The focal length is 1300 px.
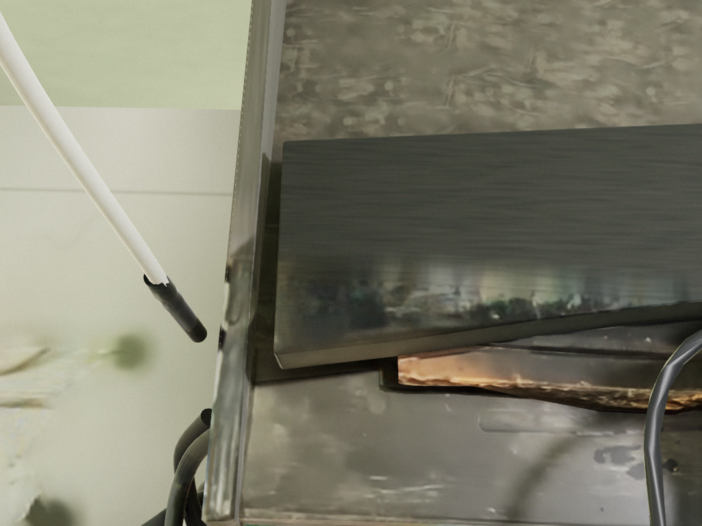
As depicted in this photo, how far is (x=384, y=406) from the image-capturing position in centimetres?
65.7

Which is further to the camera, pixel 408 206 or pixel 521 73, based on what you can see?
pixel 521 73

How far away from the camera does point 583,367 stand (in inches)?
25.06

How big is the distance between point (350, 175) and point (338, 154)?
0.014 m

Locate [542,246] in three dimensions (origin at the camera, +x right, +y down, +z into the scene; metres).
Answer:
(0.093, -0.008, 0.631)

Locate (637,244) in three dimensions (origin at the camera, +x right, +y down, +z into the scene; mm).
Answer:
(138, -9, 628)

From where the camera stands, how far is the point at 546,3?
73.4cm

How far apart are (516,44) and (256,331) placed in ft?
0.714

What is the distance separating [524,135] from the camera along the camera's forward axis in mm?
653

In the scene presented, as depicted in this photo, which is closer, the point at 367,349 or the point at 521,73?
the point at 367,349

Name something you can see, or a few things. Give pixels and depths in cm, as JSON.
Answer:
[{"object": "brown wooden board", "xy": [478, 368], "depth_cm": 64.1}, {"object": "dark hose", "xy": [180, 477], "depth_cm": 75.1}, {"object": "dark rectangular block", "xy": [360, 231], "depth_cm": 64.2}]

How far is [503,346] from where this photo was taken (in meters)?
0.647

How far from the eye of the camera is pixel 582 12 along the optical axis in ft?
2.394

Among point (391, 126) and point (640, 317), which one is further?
point (391, 126)

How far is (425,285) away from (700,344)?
14.8 centimetres

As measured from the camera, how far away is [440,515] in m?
0.636

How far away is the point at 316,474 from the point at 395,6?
27.1 cm

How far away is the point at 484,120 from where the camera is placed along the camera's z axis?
71.0 cm
